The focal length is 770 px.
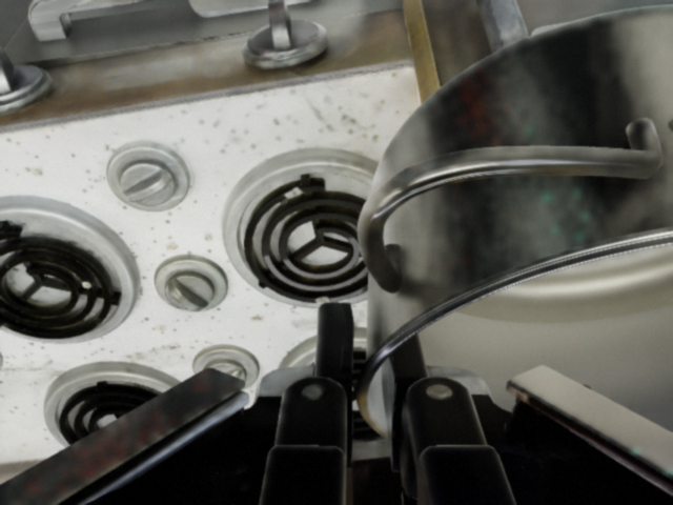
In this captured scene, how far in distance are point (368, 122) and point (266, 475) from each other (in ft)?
1.25

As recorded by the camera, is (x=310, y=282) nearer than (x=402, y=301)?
No

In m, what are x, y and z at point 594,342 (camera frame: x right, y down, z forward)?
(0.080, 0.028, 0.238)

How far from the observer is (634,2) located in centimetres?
47.6

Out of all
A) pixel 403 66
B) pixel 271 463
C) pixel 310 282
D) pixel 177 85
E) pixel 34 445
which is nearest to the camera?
pixel 271 463

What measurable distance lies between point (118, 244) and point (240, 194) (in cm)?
10.0

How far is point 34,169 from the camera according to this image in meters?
0.50

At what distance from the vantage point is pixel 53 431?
0.66 metres

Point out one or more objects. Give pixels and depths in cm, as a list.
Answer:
- hob knob [181,295]: 54.1 cm
- oven knob [269,43]: 48.7 cm

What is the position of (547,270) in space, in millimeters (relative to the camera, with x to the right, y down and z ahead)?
(34, 3, 123)

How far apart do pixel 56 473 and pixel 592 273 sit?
7.14 inches

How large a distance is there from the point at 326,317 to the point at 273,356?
450 mm

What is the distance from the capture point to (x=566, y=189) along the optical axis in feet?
0.43

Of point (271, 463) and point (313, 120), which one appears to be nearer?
point (271, 463)

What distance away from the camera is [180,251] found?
0.54 m

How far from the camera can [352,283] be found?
550mm

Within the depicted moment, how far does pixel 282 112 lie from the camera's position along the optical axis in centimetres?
47.1

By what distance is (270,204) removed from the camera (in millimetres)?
493
